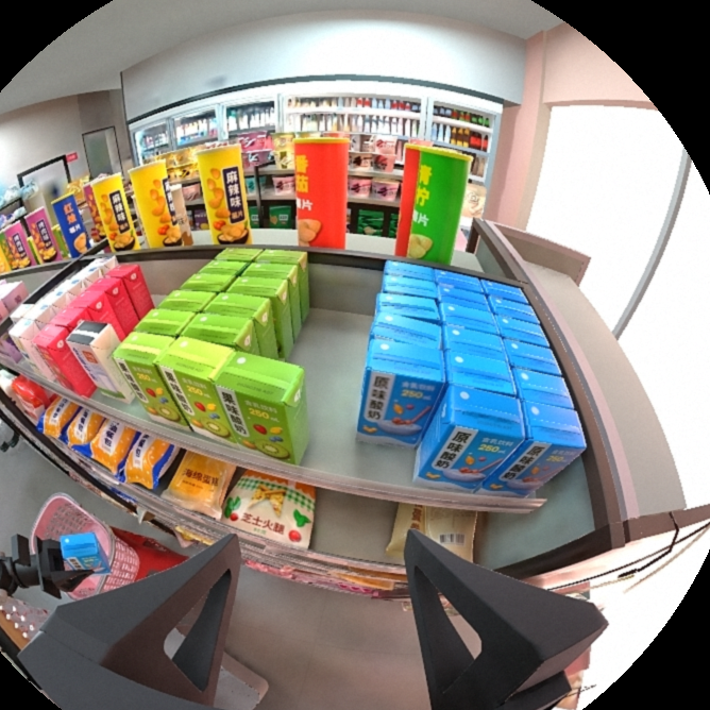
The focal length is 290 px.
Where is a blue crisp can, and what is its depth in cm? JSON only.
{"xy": [73, 218], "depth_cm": 49.8}
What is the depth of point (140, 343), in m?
0.247
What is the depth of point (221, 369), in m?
0.222
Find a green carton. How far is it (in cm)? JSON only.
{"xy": [253, 409], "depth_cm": 21.5}
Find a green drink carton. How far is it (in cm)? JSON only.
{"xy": [159, 399], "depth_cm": 26.5}
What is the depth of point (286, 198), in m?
1.394
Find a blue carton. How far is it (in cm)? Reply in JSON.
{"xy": [392, 415], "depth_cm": 25.4}
